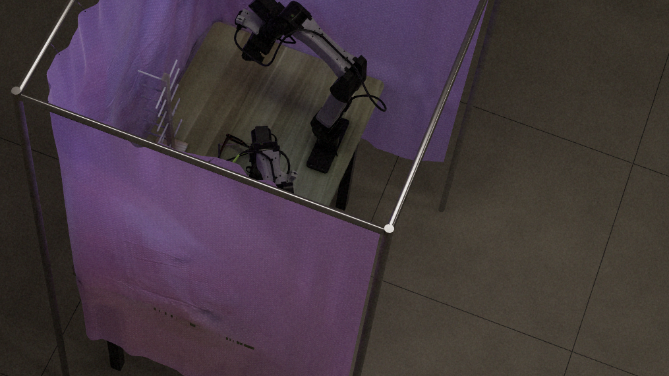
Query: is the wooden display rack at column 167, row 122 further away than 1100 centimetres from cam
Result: No.
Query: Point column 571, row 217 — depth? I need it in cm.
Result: 542
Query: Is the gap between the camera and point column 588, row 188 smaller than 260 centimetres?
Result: No.
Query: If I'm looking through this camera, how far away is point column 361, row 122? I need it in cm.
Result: 467
